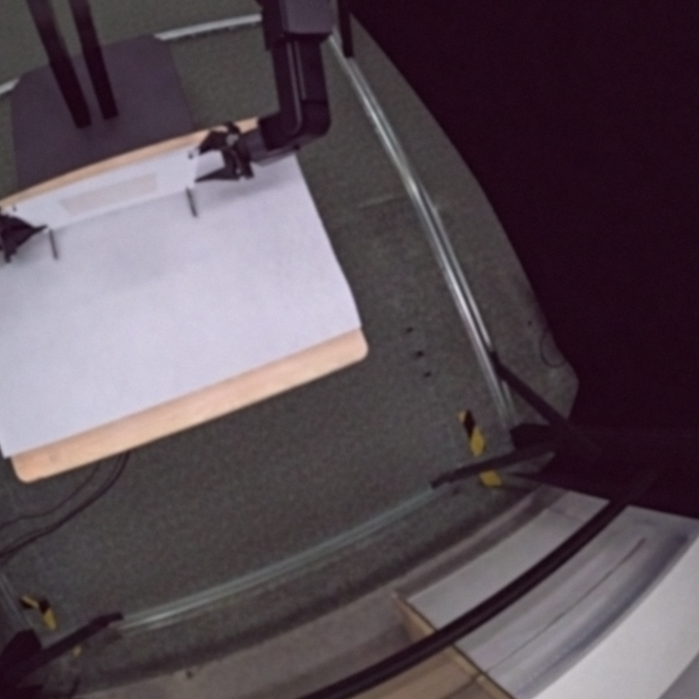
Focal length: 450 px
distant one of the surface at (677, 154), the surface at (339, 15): surface at (339, 15)
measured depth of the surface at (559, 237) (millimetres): 1515
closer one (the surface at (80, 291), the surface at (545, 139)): surface at (80, 291)
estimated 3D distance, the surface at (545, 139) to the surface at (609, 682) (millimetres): 1749
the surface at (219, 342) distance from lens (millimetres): 846
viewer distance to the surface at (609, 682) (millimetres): 912
